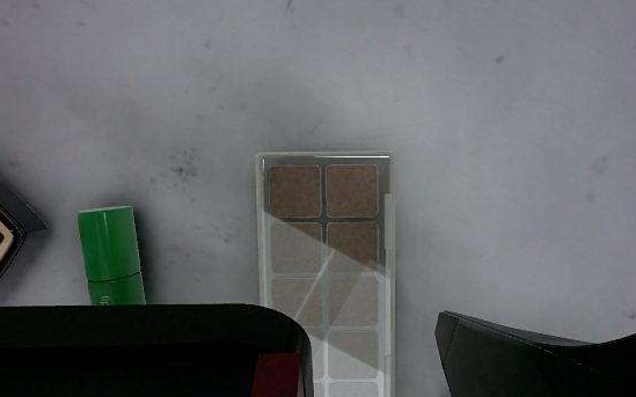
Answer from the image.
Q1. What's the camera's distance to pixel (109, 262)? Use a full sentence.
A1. The range from the camera to pixel (109, 262) is 158 millimetres.

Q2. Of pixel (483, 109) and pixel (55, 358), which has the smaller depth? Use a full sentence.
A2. Out of pixel (483, 109) and pixel (55, 358), closest to the camera is pixel (55, 358).

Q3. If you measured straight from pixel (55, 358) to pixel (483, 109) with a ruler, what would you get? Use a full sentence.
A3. As the crow flies, pixel (55, 358) to pixel (483, 109) is 171 millimetres.

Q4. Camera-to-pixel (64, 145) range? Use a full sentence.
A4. The distance from the camera to pixel (64, 145) is 174 millimetres.

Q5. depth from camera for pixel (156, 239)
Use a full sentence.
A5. In camera coordinates, pixel (156, 239) has a depth of 176 millimetres.

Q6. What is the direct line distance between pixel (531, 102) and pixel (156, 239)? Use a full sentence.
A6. As the crow flies, pixel (531, 102) to pixel (156, 239) is 166 millimetres.

